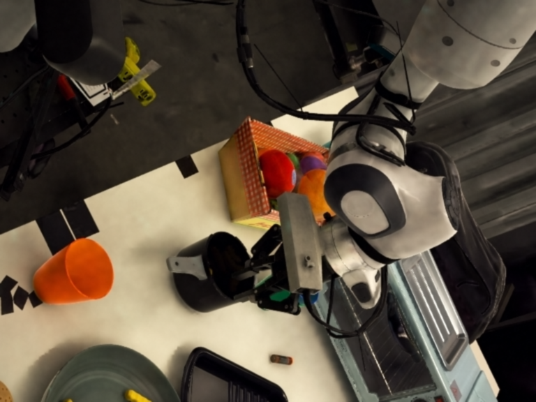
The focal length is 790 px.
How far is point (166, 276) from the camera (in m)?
1.200
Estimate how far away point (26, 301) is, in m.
0.972
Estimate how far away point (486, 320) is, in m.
1.905
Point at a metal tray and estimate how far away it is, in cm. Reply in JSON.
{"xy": [444, 317], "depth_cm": 148.4}
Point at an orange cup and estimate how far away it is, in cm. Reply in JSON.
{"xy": [64, 275], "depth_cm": 93.6}
